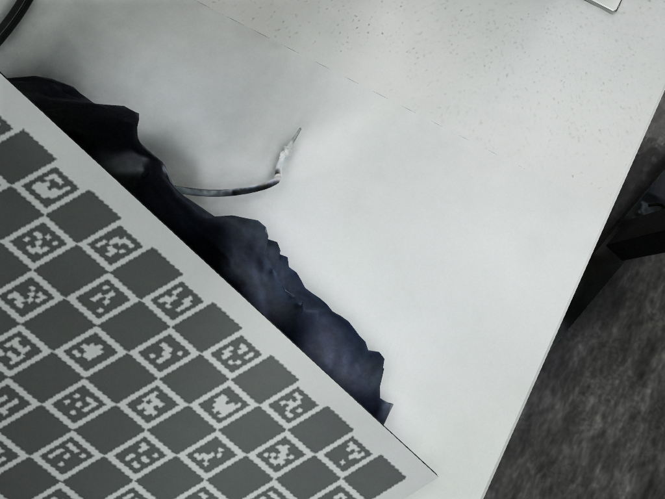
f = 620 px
Question: Say how far the point at [402, 403] is from the point at [515, 484]. Give it in mm.
Answer: 1010 mm

Question: depth check: the point at [71, 356] vs the point at [195, 160], which is farther
Answer: the point at [195, 160]

Question: what is distance of the point at [402, 403] to the camera
Give it in mm.
Answer: 493 mm

